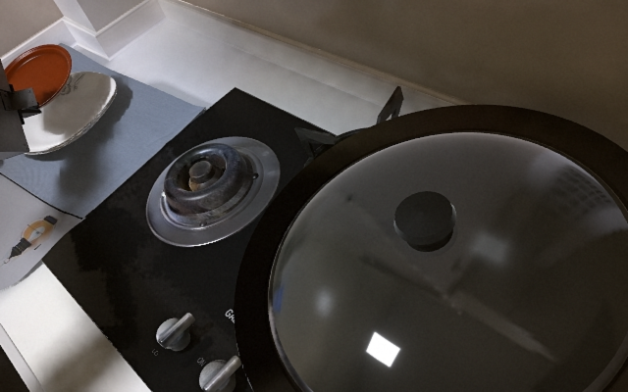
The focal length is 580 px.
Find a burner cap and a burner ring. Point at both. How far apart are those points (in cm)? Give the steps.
Burner cap: pixel (205, 170), depth ≈ 80.4 cm
Burner ring: pixel (232, 181), depth ≈ 78.5 cm
Difference in the image plane ≈ 4.3 cm
Depth difference = 80.4 − 78.5 = 1.9 cm
Distance = √(difference in the image plane² + depth difference²) = √(4.3² + 1.9²) = 4.7 cm
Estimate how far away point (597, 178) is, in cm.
47.0
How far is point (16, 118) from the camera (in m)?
0.864
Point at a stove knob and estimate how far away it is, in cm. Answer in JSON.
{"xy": [168, 333], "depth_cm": 64.9}
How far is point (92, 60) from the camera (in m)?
1.195
